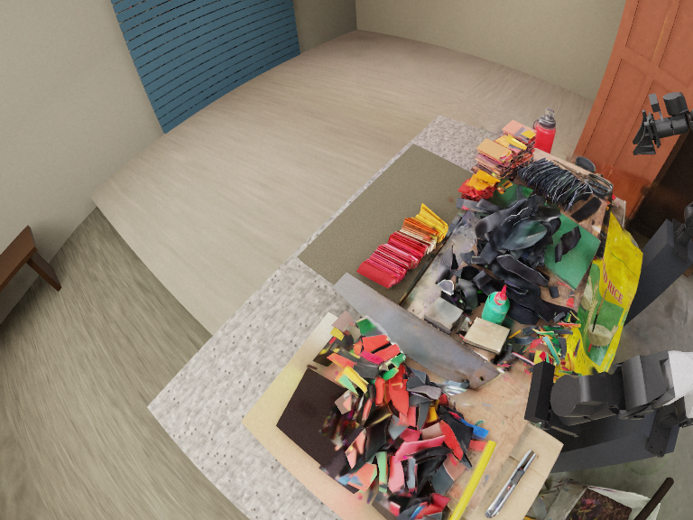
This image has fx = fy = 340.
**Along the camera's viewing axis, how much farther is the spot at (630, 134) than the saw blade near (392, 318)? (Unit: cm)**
62 cm

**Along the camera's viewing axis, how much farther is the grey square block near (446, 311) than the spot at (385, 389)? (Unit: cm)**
10 cm

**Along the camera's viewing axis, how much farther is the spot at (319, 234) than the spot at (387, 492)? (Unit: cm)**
42 cm

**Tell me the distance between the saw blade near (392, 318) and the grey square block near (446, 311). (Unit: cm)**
12 cm

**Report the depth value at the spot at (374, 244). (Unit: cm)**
92 cm

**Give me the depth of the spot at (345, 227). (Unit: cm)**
96 cm

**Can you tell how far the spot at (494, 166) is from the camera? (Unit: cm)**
93 cm

